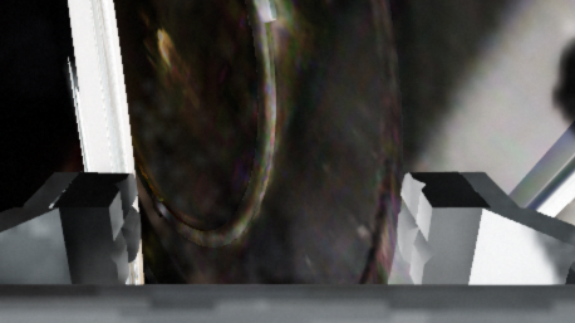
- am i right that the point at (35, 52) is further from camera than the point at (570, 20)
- yes
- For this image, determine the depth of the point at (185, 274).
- That's 15.7 inches.
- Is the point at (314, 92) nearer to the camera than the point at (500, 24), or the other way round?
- The closer one is the point at (500, 24).
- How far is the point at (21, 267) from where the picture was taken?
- Close to 3.0 inches.
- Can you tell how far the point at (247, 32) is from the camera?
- Approximately 9.2 inches.
